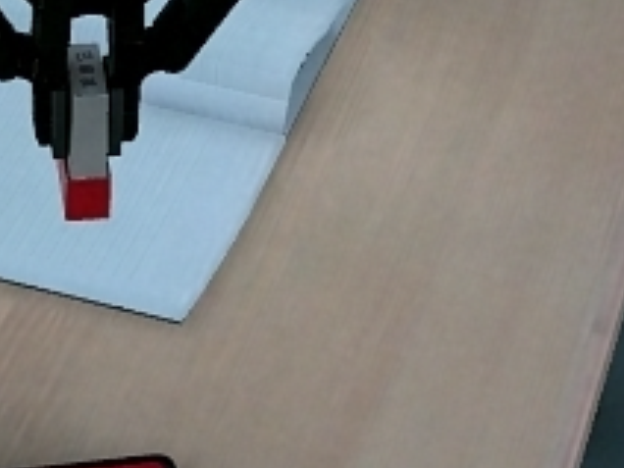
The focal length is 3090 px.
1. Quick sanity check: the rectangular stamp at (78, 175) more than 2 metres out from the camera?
no
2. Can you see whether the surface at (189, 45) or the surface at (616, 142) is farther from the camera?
the surface at (616, 142)
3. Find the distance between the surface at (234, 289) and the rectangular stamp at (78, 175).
0.19 metres
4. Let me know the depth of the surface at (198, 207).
1.45 metres
